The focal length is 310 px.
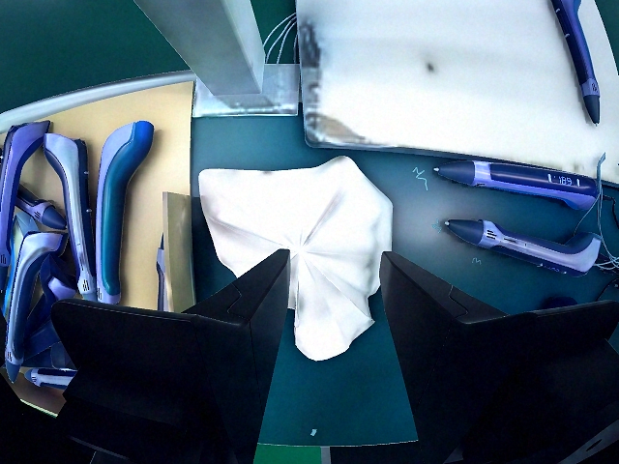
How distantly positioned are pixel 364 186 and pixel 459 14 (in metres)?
0.196

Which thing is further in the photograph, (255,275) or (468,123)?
(468,123)

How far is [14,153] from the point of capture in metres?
0.192

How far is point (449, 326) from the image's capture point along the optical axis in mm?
60

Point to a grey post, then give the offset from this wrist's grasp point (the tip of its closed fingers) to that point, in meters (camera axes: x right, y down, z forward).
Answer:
[230,70], offset (-0.063, -0.121, 0.072)

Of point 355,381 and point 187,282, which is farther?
point 355,381

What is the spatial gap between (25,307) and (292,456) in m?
1.242

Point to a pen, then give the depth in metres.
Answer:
[32,209], 0.217 metres

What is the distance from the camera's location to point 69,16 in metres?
0.227

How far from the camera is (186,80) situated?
0.231 meters

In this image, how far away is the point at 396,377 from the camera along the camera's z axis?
0.249 meters

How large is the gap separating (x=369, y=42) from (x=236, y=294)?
0.232 metres

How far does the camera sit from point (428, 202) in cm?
23.9

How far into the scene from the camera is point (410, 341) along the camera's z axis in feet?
0.260

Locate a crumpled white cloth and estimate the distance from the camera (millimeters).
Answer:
[341, 213], 207 millimeters

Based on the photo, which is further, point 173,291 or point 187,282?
point 187,282

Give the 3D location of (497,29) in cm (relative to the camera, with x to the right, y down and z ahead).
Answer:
(18.1, -19.5, 21.2)

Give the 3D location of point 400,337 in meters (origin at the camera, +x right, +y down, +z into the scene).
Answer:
(0.027, 0.032, 0.086)

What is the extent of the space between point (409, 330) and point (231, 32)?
0.527 ft

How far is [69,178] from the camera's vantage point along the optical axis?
0.691 ft
